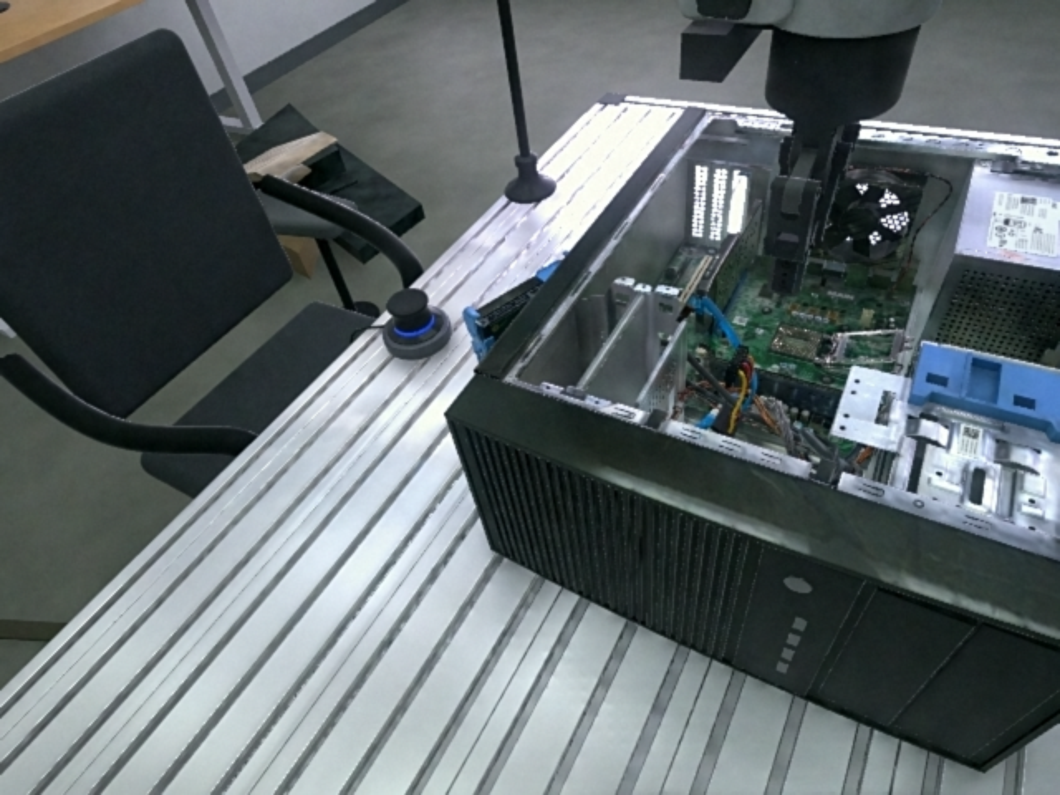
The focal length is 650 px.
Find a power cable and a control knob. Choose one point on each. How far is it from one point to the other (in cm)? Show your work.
Power cable: at (726, 428), depth ≈ 41.2 cm
Control knob: at (429, 330), depth ≈ 71.1 cm
Difference across the image ≈ 25.2 cm
Depth difference = 71.1 - 41.2 = 29.9 cm
Straight-line distance = √(difference across the image² + depth difference²) = √(25.2² + 29.9²) = 39.1 cm
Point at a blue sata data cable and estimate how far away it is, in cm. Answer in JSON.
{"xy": [703, 305], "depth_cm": 41.0}
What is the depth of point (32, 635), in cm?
139.0
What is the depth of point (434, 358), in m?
0.714
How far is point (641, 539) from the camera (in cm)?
39.5
